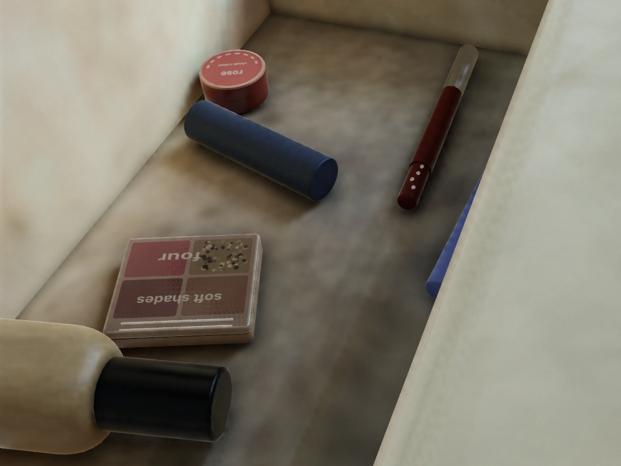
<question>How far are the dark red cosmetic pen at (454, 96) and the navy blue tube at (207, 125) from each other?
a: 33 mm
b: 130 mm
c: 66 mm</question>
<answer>b</answer>
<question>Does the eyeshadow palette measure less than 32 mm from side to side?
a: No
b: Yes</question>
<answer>a</answer>
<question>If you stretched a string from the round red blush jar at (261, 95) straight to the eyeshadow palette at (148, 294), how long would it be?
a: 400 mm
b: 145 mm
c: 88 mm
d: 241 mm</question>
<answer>b</answer>
